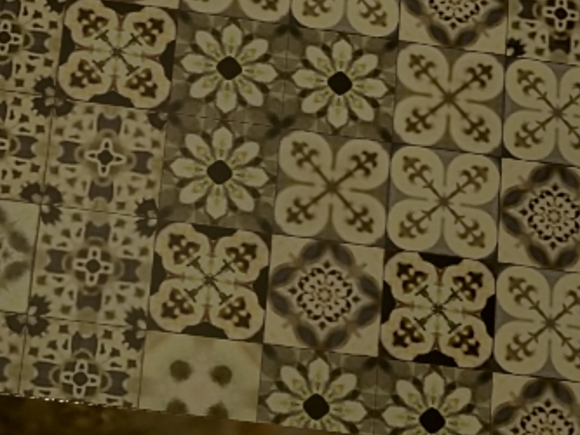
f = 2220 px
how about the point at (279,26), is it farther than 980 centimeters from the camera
No
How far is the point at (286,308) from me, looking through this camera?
Approximately 379 centimeters
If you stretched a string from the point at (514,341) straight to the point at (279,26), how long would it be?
Approximately 70 centimeters
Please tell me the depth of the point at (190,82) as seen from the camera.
Approximately 390 centimeters
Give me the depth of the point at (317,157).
Approximately 389 centimeters
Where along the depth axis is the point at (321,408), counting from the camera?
Approximately 374 centimeters
